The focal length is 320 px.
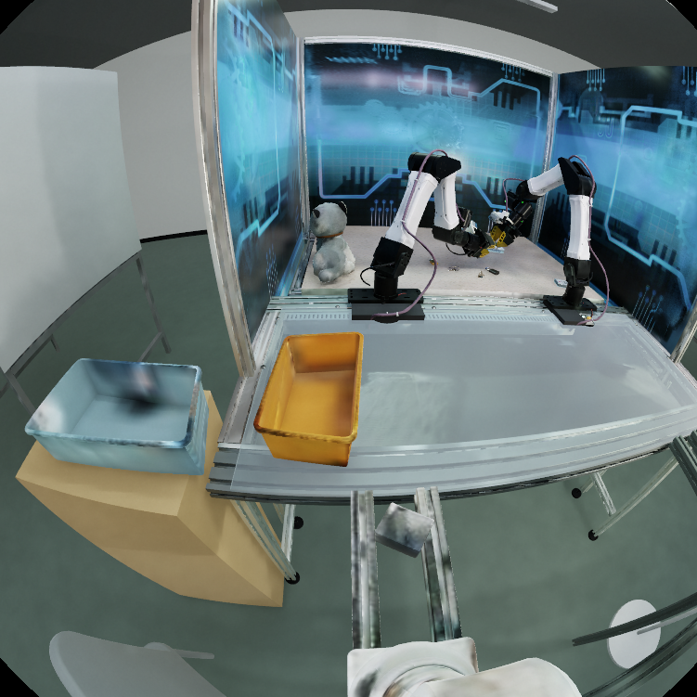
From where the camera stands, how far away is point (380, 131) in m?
1.221

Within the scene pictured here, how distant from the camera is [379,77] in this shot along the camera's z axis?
1064mm

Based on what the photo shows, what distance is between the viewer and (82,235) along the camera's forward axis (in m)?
1.021

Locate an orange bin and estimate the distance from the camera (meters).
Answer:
(308, 374), 0.619 meters

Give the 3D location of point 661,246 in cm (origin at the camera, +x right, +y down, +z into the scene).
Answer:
(102.8, -33.4, 66.8)

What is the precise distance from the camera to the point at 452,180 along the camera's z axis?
0.771m

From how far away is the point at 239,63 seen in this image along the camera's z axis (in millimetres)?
442

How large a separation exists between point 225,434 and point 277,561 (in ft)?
1.691

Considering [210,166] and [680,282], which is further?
[680,282]

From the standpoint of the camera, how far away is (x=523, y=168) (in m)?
1.280

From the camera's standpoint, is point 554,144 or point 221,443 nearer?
point 221,443

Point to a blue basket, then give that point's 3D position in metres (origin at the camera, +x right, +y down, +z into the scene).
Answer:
(128, 416), at (-0.384, 0.119, 0.466)

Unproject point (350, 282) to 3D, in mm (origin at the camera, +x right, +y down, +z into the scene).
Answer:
(6, -199, 962)

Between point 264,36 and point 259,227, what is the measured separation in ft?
1.801

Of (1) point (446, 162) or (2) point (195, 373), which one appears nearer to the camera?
(2) point (195, 373)

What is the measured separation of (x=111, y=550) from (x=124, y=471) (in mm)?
375

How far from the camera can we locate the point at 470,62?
0.988m

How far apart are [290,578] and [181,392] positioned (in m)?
0.830

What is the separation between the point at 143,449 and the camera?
1.134 feet
